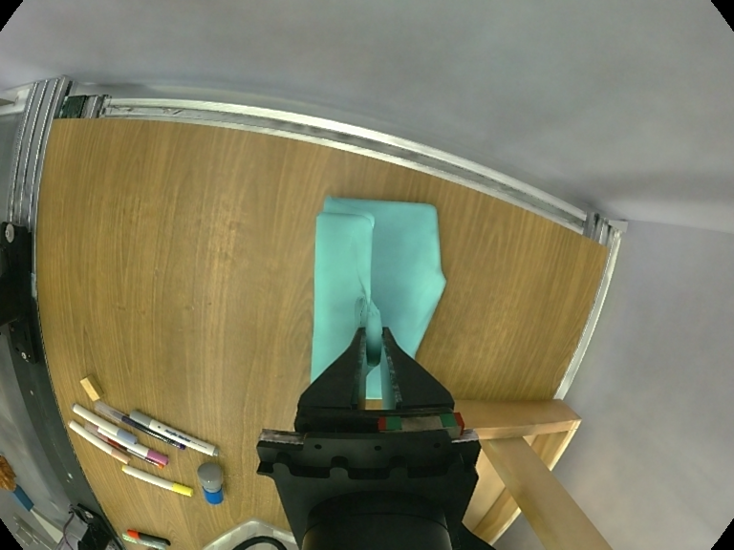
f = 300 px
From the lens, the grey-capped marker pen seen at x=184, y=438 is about 27.9 centimeters away.
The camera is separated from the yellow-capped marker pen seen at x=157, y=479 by 29.4 centimeters.
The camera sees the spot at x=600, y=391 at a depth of 28.9 centimeters.
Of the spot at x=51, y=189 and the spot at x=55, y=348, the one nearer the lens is the spot at x=51, y=189.
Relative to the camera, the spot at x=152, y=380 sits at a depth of 26.9 centimeters.
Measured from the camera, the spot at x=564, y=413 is 29.0 centimeters away.
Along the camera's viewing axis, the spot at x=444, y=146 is 32.2 centimeters out.
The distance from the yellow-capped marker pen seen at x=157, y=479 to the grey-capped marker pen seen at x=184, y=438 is 13.6 centimeters.
